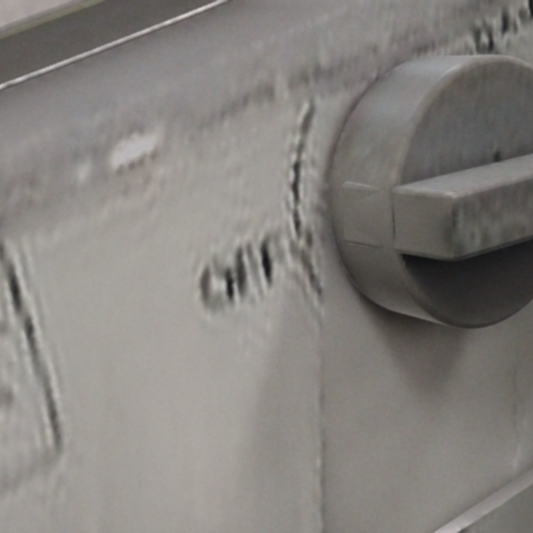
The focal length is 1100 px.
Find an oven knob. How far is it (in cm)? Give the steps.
Pixel: (441, 203)
Edge pixels: (457, 55), (457, 327)
Size in pixels = 327 − 55 = 272 px
Physical size ≈ 3.9 cm
Distance from the camera = focal length × physical size ÷ size in pixels = 1100 × 3.9 ÷ 272 = 15.8 cm
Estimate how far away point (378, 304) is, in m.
0.172
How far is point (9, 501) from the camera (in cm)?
14.3
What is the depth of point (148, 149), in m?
0.146
